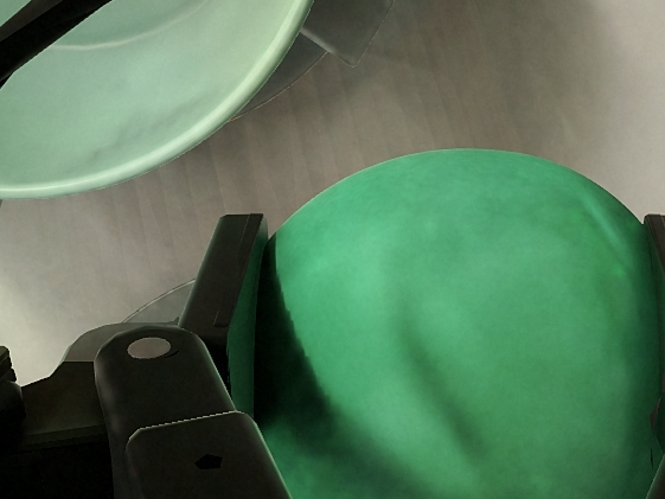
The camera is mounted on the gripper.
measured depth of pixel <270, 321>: 18.0 centimeters
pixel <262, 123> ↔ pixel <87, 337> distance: 15.7 centimeters
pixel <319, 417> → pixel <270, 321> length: 1.4 centimeters
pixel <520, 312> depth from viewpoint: 16.9 centimeters
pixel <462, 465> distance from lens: 16.9 centimeters
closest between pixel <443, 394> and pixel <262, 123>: pixel <443, 394>
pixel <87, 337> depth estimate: 16.6 centimeters
